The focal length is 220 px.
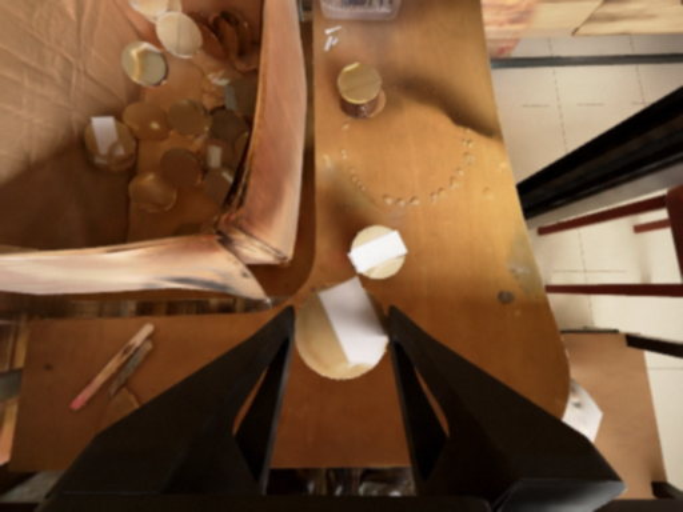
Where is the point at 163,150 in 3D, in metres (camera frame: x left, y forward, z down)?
(0.277, 0.339, -0.165)

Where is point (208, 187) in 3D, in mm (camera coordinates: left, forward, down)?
(180, 294, -93)

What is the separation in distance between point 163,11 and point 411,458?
490 mm

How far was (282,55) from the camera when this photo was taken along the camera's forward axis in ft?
0.577

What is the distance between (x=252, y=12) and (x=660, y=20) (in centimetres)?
162.2

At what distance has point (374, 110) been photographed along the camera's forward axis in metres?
0.270

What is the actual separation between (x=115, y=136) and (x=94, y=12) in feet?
0.524

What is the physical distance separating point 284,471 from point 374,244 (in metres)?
0.674

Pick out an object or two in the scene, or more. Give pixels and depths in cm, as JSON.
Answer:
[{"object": "tan disc", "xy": [340, 327], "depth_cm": 11.4}, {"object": "clear plastic container", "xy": [327, 10], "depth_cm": 28.1}, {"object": "dark red chair", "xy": [674, 199], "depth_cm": 58.1}]

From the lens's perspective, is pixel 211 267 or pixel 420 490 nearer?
pixel 420 490

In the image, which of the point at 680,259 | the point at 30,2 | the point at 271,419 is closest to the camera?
the point at 271,419

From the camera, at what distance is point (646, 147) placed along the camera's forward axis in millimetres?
321

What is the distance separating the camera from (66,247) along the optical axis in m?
0.246

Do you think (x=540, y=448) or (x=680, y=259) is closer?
(x=540, y=448)

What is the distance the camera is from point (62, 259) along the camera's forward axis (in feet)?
0.426

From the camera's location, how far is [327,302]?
0.115m

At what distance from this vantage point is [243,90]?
0.297 m

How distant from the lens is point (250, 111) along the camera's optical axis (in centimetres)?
30.0
